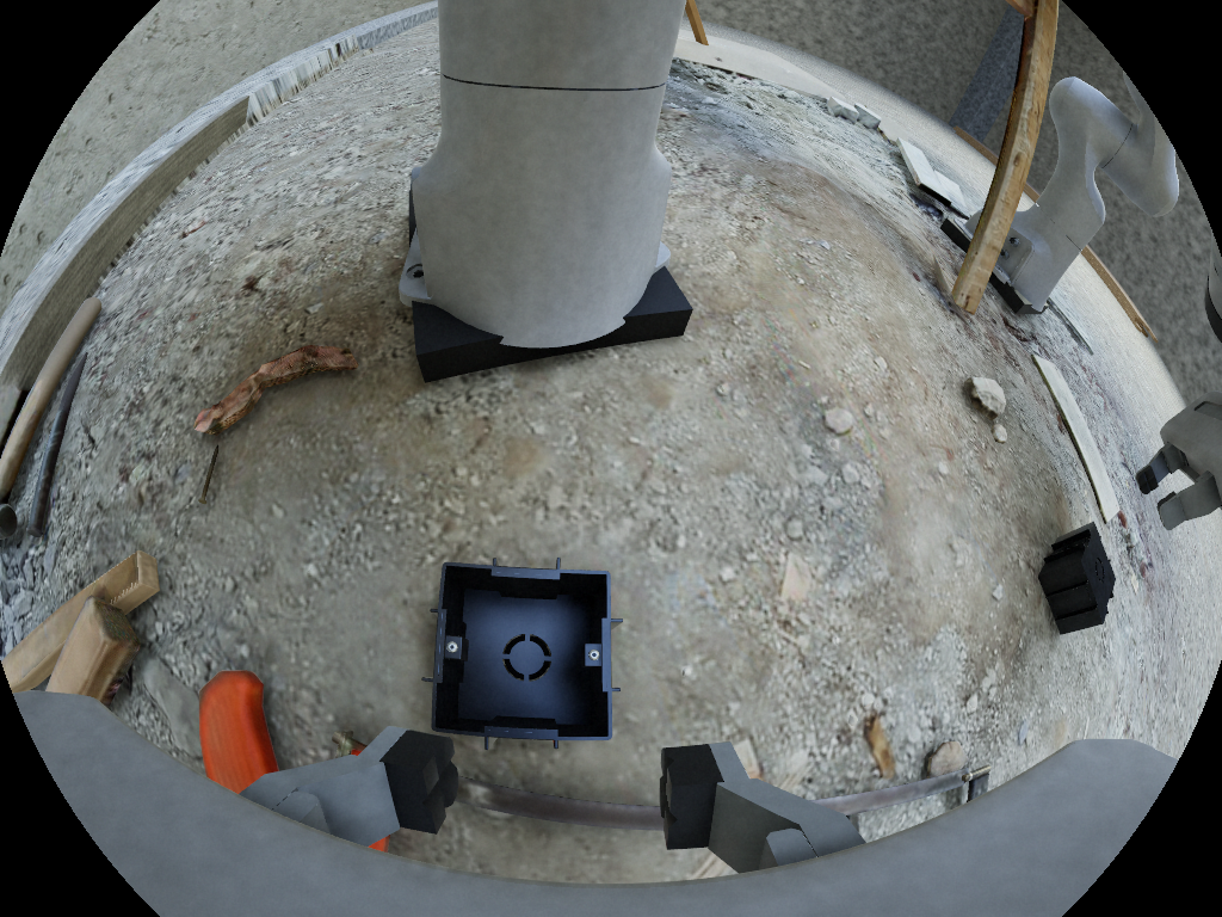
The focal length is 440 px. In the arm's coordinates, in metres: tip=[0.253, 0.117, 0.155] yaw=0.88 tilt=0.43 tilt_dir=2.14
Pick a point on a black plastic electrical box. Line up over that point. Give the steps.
Black plastic electrical box: pixel (578, 675)
Where the gripper would land: (551, 734)
Gap right in the image: about 0.012 m
Gap up in the image: about 0.023 m
Image right, in the arm's axes = (cos(yaw), sin(yaw)) = (cos(0.88), sin(0.88)) = (0.637, 0.771)
Image up, in the arm's axes = (-sin(yaw), cos(yaw)) = (-0.771, 0.637)
Move = gap right * image right + gap up * image up = 0.012 * (0.637, 0.771) + 0.023 * (-0.771, 0.637) = (-0.010, 0.024) m
New position = tip + move = (0.253, 0.117) + (-0.010, 0.024) = (0.243, 0.141) m
Length of the move = sqrt((-0.010)^2 + 0.024^2) = 0.026 m
Already lined up (within 0.02 m)? 0.026 >= 0.02, so no
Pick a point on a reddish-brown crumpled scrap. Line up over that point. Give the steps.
Reddish-brown crumpled scrap: pixel (295, 361)
Where the gripper would land: (551, 734)
Gap right in the image: about -0.178 m
Gap up in the image: about 0.184 m
Image right, in the arm's axes = (cos(yaw), sin(yaw)) = (cos(0.88), sin(0.88)) = (0.637, 0.771)
Image up, in the arm's axes = (-sin(yaw), cos(yaw)) = (-0.771, 0.637)
Move = gap right * image right + gap up * image up = -0.178 * (0.637, 0.771) + 0.184 * (-0.771, 0.637) = (-0.255, -0.020) m
New position = tip + move = (0.253, 0.117) + (-0.255, -0.020) = (-0.002, 0.097) m
Length of the move = sqrt((-0.255)^2 + (-0.020)^2) = 0.256 m
Already lined up (within 0.02 m)? 0.256 >= 0.02, so no
